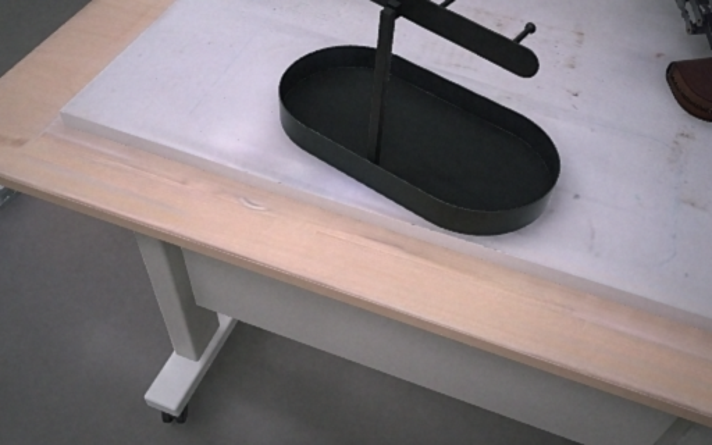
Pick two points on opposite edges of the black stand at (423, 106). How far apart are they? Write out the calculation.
Actual size ≈ 28.5 cm
Endpoints: (288, 67), (554, 145)
Size in the image = sqrt((554 - 288)^2 + (145 - 67)^2) = 277 px
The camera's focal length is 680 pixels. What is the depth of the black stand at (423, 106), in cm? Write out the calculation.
Depth = focal length * actual size / size in the image = 680 * 28.5 / 277 = 70.0 cm
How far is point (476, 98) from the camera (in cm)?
69.6
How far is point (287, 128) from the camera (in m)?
0.68
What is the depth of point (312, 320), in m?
0.95
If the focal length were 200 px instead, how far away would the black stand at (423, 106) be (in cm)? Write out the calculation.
Depth = focal length * actual size / size in the image = 200 * 28.5 / 277 = 20.6 cm
